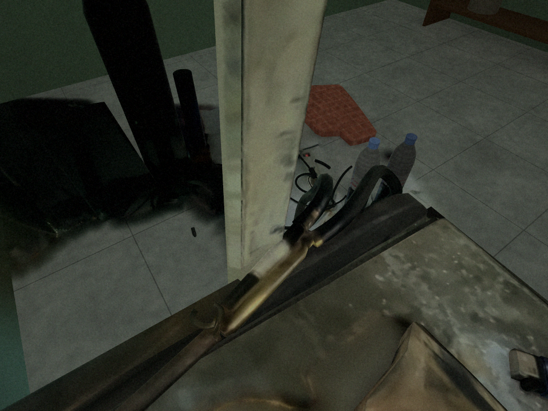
Question: Which is nearest the camera out of the dark slender cylinder @ x=202, y=155 and the black gas cylinder @ x=148, y=83?
Answer: black gas cylinder

Question: Please tell me the depth of the reddish-orange mat @ x=354, y=125 as seen from the camera. (Unit: cm) No need to be exact. Leave out the unit.
Answer: 153

Question: How far does the gas torch @ x=242, y=300 lie from the point of view of this shot, in cm? No need to be exact. Leave out the unit.
Answer: 18

Question: How far are the gas torch @ x=242, y=300 and the black gas cylinder @ x=148, y=83 from each other, in cm? No need to be exact. Leave out the unit.
Answer: 101

